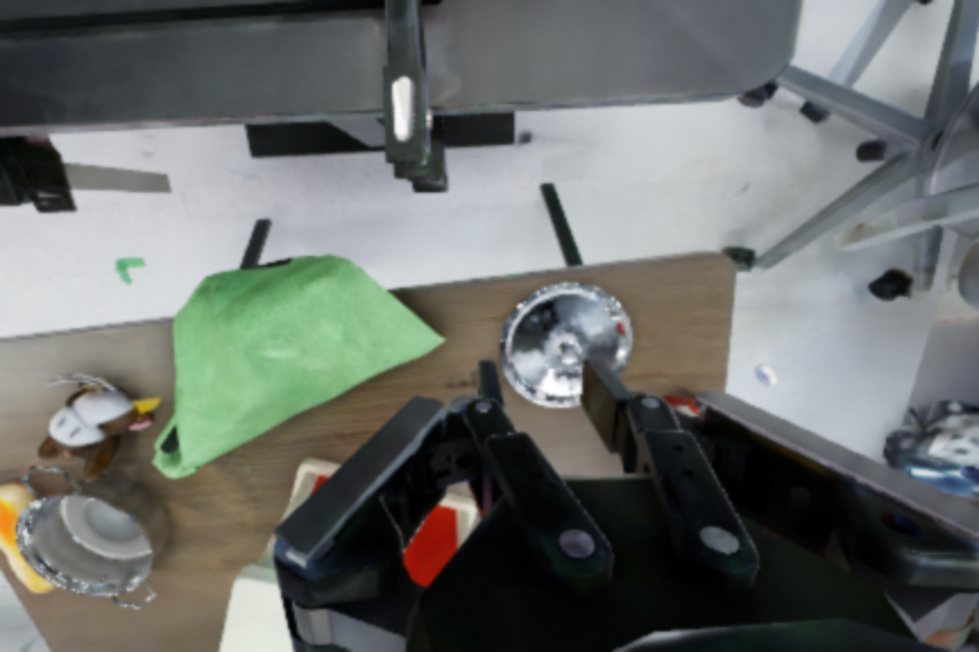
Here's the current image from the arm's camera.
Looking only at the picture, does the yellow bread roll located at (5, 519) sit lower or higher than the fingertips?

lower

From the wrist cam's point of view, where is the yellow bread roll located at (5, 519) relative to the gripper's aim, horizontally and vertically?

385 millimeters to the left, 164 millimeters down

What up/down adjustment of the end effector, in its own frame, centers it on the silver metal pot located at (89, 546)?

212 millimeters down

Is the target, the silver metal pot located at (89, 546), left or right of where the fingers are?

left

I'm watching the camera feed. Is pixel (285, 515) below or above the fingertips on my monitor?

below

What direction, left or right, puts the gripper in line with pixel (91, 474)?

left

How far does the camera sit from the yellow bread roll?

311 millimeters

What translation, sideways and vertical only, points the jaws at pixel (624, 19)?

42 millimeters to the right, 151 millimeters up

